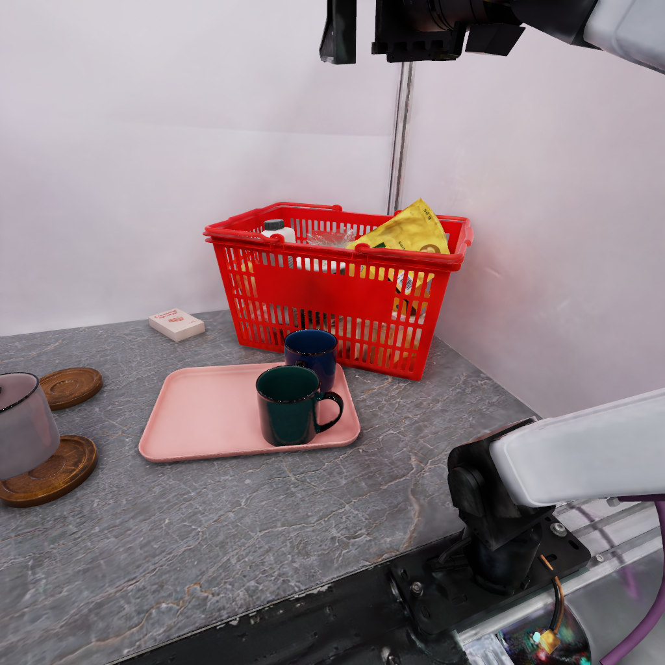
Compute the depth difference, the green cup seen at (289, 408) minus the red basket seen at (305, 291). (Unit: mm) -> roughly -178 mm
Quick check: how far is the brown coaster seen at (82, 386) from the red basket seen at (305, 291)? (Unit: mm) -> roughly 406 mm
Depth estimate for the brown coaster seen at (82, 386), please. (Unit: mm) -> roughly 655 mm
